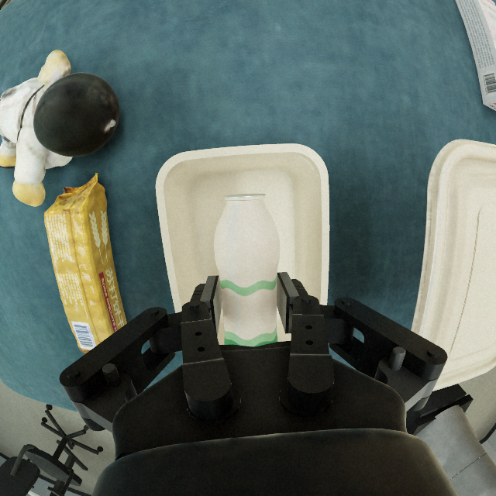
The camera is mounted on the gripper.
Input: What is the forward (approach-axis) distance from the jaw tips to the gold biscuit packet at pixel (87, 211)?
Output: Around 47 mm forward.
Input: Calculate the gripper-frame translation, excluding approach, that aligns the gripper with the gold biscuit packet at pixel (87, 211).
Output: Go 133 mm to the left and 48 mm up.
